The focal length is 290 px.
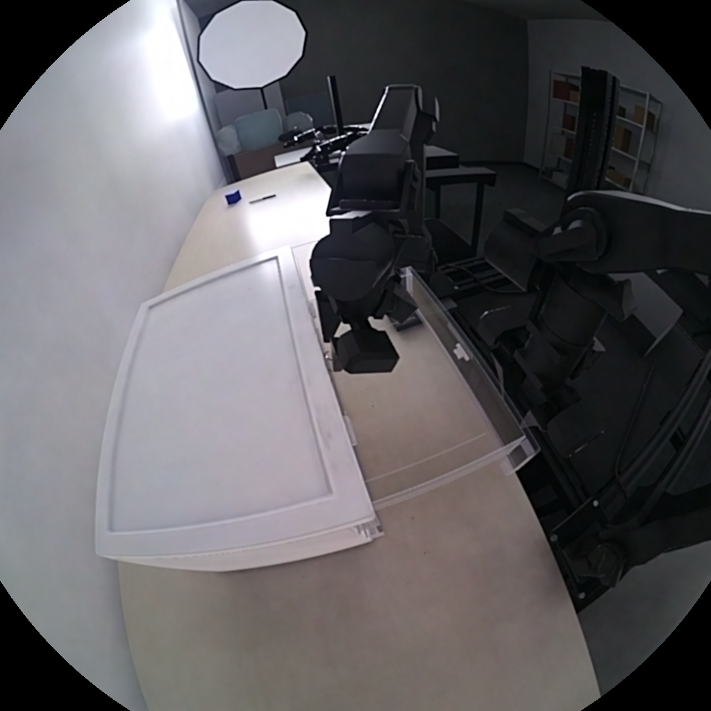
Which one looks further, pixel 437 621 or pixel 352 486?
pixel 437 621

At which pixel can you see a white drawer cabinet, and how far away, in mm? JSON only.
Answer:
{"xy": [180, 435], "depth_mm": 209}

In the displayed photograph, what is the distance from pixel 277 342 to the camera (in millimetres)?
261

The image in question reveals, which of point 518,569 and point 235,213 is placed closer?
point 518,569

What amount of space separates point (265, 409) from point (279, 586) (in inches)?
11.39

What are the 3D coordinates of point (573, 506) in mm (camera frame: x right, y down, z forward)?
(338, 234, 316)

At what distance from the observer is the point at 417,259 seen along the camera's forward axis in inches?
18.55

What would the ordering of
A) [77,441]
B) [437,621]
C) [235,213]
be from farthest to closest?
[235,213] → [77,441] → [437,621]

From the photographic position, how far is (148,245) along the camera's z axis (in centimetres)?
76.3

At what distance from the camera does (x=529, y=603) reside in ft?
0.771

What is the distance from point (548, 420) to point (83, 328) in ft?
2.640

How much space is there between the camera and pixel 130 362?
0.274 metres

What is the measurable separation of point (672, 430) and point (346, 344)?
0.644m

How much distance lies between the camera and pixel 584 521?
26.6 centimetres

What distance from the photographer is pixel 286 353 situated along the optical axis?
25.2cm

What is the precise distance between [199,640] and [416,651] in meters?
0.313

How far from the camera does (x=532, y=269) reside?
207mm

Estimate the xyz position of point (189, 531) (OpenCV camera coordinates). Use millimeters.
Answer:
(-116, 124, 154)
